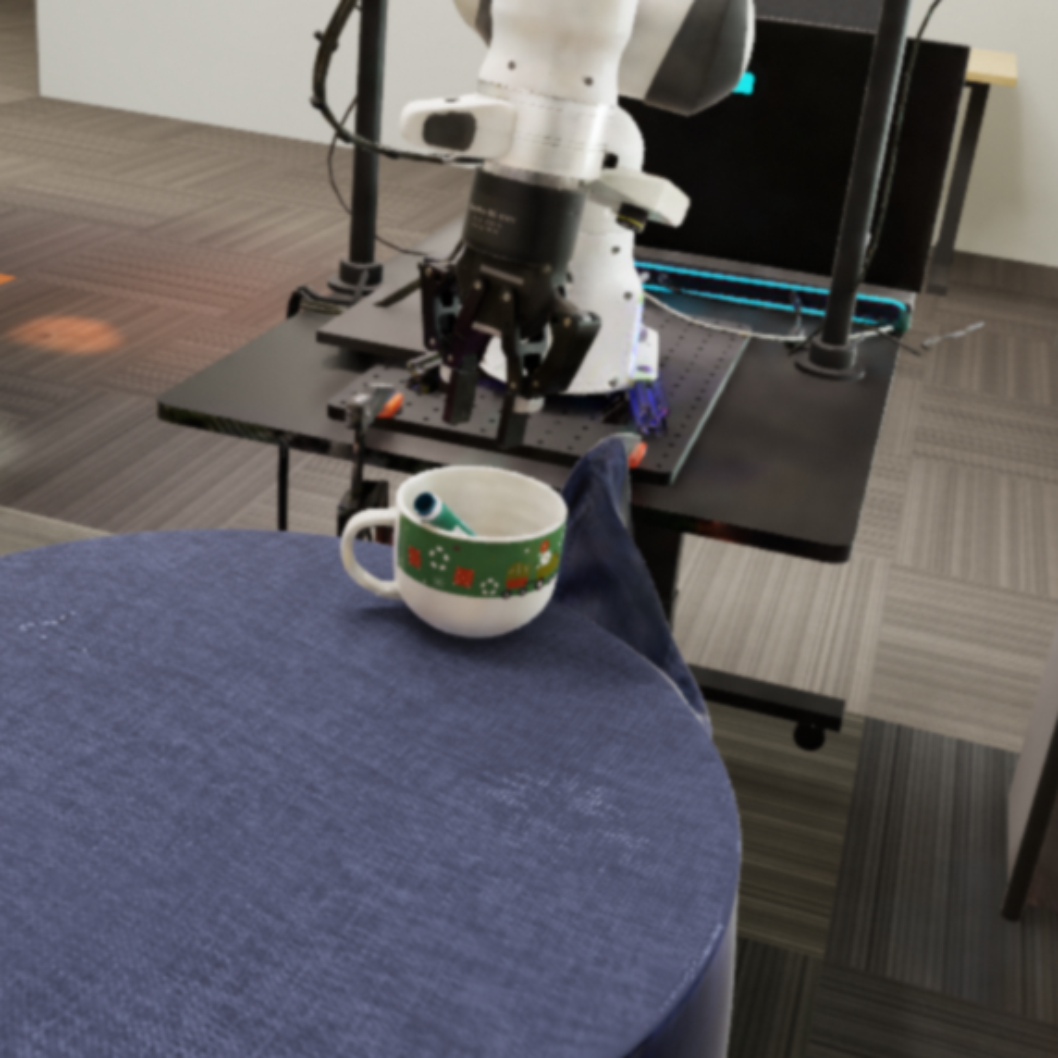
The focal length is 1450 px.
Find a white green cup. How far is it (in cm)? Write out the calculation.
Position in the image: (476, 581)
Edges: (346, 525), (558, 568)
Apparent size = √((558 − 346)² + (568 − 525)²) = 216 px
True size ≈ 14.9 cm
Distance = focal length × true size ÷ apparent size = 1450 × 14.9 ÷ 216 = 100.0 cm
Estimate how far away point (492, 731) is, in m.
0.91
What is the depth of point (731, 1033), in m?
1.70
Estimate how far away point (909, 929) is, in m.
1.90
